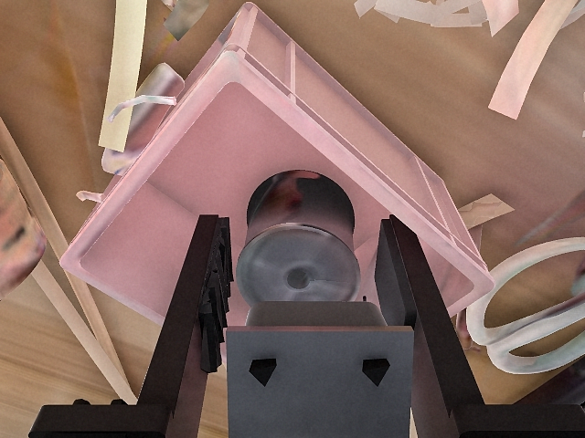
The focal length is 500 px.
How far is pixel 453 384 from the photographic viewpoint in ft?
0.370

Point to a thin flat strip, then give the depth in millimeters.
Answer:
[508, 92], 154 millimeters

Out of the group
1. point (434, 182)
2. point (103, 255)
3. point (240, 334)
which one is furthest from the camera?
point (434, 182)

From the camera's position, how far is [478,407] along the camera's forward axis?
0.103 metres

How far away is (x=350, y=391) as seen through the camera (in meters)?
0.073

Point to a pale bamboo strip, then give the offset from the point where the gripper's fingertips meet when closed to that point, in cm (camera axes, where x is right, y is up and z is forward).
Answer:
[101, 363], offset (-10.5, -6.6, 8.7)

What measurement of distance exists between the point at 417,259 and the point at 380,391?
82 mm

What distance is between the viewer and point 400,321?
0.139m

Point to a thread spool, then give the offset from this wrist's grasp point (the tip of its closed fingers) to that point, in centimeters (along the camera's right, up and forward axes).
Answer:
[281, 233], offset (-0.8, 0.6, -0.2)

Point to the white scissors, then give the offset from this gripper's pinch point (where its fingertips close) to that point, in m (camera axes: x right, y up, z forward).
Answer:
(565, 314), offset (0.128, -0.036, 0.063)

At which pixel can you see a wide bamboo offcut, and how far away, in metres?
[494,207], 0.211 metres

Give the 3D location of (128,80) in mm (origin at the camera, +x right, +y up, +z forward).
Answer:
(-54, 45, 163)

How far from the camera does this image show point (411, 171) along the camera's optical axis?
0.191 m

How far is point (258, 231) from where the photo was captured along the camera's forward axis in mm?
182

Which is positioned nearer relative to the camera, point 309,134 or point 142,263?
point 309,134

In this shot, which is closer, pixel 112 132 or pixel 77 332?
pixel 112 132

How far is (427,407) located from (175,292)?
0.237 feet

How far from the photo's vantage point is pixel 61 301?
23.8 centimetres

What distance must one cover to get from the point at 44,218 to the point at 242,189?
8.9 centimetres

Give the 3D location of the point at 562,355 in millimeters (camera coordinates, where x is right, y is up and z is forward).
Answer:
(142, -72, 263)

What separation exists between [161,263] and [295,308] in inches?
4.31

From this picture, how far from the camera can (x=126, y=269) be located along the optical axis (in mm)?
169
